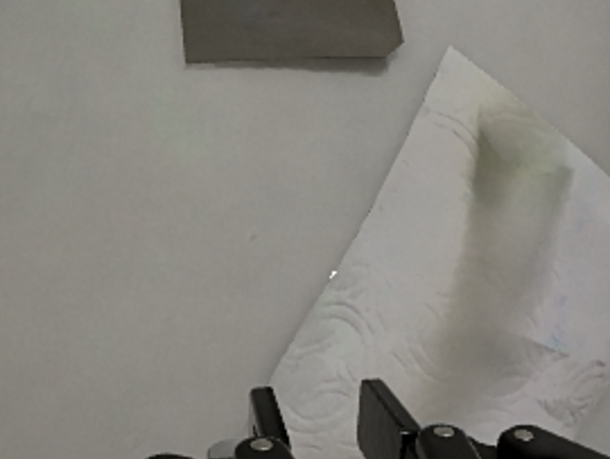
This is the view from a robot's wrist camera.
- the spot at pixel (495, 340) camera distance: 27.6 centimetres
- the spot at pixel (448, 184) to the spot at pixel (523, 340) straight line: 8.5 centimetres
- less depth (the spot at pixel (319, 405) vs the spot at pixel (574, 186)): the spot at pixel (319, 405)
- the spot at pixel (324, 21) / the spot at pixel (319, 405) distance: 17.6 centimetres
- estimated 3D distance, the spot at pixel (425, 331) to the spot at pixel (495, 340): 3.9 centimetres
